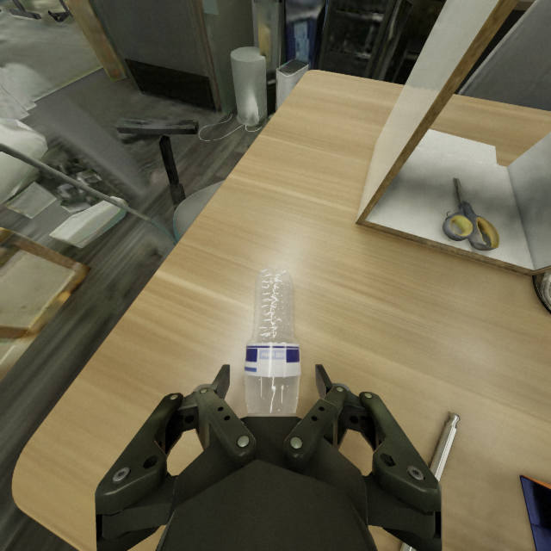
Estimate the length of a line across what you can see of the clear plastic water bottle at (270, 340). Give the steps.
True span ≈ 5.5 cm
Edges: (249, 340), (295, 340)
Span in pixels = 295 - 249 = 46 px
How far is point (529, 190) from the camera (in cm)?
33.9
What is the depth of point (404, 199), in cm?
35.5
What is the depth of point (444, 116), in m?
0.525
